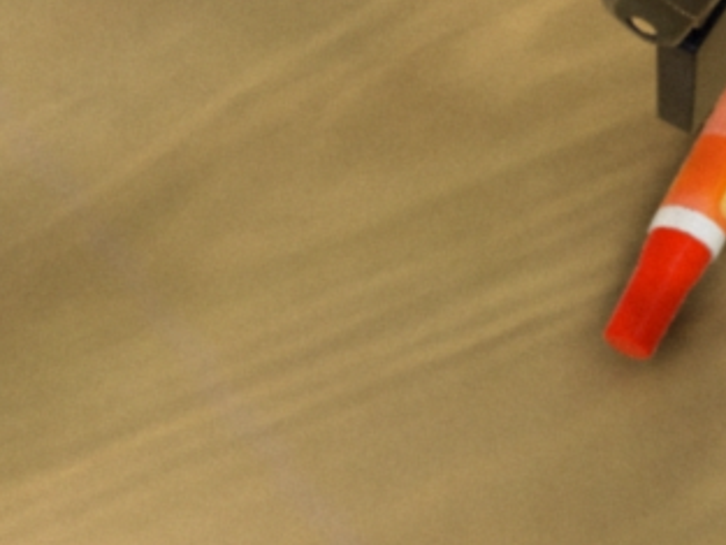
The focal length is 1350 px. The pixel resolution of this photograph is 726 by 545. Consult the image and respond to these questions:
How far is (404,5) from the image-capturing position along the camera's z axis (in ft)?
1.229

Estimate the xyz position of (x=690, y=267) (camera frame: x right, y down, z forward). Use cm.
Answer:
(7.1, -0.1, 30.7)

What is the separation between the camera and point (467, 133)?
1.153 feet

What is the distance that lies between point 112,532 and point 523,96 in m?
0.151

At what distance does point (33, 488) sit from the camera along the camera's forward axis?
33.7 centimetres

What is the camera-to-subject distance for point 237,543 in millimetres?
317

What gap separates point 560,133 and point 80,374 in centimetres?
13.7

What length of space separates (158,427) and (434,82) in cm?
11.6

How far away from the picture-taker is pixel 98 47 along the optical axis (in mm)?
397

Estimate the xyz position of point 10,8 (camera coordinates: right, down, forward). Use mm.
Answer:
(-109, -82, 414)

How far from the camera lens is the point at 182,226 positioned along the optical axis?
361 millimetres

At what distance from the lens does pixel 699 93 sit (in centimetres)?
23.7

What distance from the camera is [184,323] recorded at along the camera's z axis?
34.7 centimetres

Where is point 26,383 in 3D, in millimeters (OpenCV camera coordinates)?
(-89, 29, 351)

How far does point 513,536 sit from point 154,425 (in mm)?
94

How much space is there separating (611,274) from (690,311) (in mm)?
20

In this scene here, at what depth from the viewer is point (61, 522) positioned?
13.01 inches
